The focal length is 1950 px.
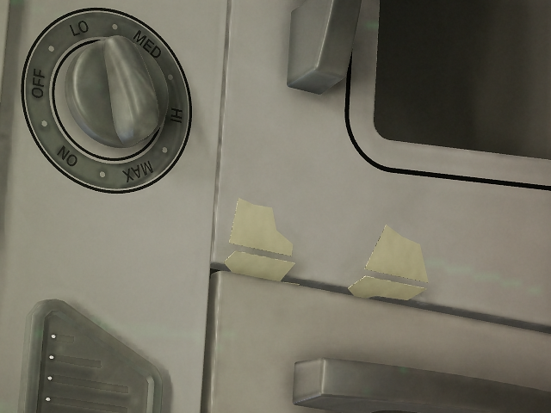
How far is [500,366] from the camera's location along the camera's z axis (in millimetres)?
663

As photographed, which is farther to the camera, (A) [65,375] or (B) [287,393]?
(B) [287,393]

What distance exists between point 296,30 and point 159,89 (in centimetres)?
5.8

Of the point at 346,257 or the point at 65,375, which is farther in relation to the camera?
the point at 346,257

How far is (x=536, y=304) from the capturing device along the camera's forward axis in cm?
67.5

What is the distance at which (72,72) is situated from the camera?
596 millimetres

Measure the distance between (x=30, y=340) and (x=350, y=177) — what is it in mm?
132

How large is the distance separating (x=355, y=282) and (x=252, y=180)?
0.048m

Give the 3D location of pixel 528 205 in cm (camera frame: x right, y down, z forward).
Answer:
(8.8, 0.0, 68.2)

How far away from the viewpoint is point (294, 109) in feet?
2.099

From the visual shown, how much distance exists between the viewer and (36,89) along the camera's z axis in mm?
593

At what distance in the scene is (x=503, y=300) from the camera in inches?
26.30

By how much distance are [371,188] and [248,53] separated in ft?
0.202

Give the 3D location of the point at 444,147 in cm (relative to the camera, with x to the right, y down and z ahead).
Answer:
(5.8, -2.0, 66.8)

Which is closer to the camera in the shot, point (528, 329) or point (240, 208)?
point (240, 208)

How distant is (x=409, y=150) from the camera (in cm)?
66.0

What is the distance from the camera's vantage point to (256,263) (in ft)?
2.019
